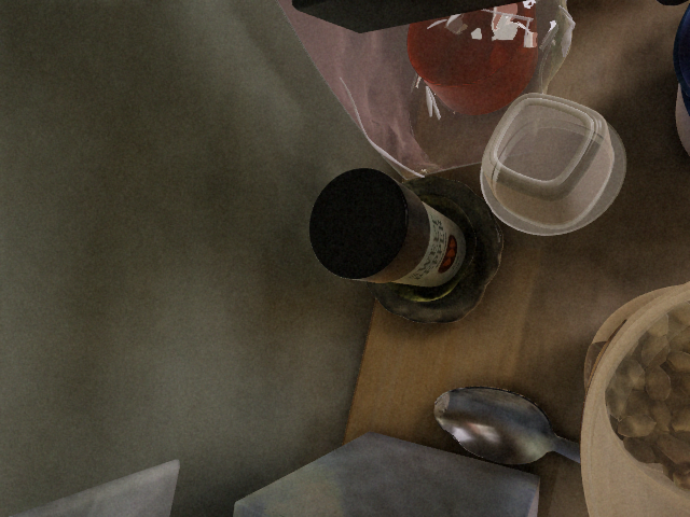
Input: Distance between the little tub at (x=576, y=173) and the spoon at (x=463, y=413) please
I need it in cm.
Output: 14.9 centimeters
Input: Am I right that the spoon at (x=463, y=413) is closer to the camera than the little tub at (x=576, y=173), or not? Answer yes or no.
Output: no
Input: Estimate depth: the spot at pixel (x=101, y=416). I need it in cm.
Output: 15.8 centimeters
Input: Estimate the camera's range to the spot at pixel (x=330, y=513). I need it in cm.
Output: 18.7 centimeters
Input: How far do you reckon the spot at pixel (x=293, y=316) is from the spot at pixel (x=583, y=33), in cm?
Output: 24.3 centimeters
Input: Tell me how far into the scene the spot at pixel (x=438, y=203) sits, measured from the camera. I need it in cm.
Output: 27.6 centimeters
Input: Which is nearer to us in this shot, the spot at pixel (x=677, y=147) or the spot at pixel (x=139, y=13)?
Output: the spot at pixel (x=139, y=13)
